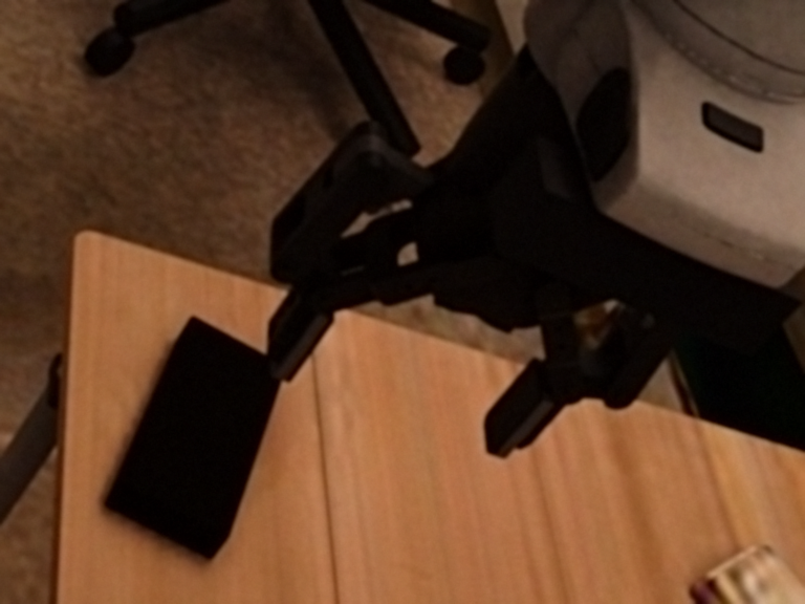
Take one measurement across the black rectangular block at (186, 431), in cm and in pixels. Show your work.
Physical size ≈ 6.3 cm
Opposite edges: (143, 412), (255, 461)
Size in the image = √((255 − 143)² + (461 − 412)²) = 122 px
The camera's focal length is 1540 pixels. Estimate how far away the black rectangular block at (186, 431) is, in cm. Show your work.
Depth = focal length × physical size ÷ size in the image = 1540 × 6.3 ÷ 122 = 79.5 cm
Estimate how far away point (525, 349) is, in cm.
183.7
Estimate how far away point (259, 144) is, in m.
1.841
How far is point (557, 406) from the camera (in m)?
0.576
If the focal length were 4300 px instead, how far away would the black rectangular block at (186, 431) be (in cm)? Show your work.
Depth = focal length × physical size ÷ size in the image = 4300 × 6.3 ÷ 122 = 222.0 cm
